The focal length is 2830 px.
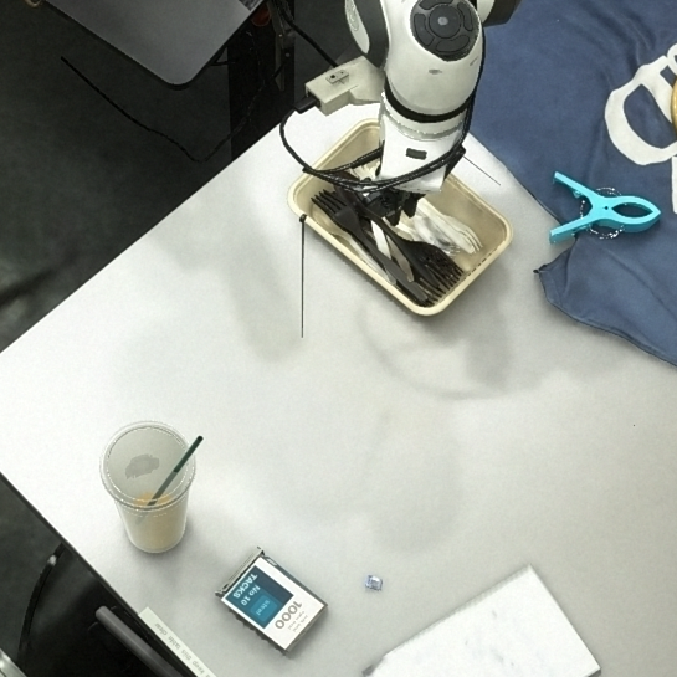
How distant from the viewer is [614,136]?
315.0 centimetres

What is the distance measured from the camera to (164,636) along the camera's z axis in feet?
9.530

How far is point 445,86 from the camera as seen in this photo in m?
2.736

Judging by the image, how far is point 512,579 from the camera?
292.7 cm

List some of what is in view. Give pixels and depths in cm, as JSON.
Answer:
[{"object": "black plastic fork", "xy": [345, 215], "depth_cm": 307.3}, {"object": "turquoise peg", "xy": [603, 215], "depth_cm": 308.7}, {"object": "white napkin", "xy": [536, 655], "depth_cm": 289.2}]

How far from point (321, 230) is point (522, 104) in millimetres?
295

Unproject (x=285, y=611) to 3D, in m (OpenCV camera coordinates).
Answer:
(-0.055, 0.280, 2.894)

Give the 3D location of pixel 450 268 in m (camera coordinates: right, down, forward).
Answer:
(0.121, -0.075, 3.058)

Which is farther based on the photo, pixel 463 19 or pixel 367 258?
pixel 367 258

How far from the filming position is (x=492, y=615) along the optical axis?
291.0cm

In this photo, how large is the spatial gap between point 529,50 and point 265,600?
28.60 inches

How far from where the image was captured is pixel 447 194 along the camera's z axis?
10.138 feet

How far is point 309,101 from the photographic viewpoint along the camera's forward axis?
2.870 m

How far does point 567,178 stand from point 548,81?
0.137 metres

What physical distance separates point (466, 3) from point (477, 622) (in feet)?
2.105

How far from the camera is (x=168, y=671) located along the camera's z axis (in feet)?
11.555

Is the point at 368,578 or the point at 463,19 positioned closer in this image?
the point at 463,19
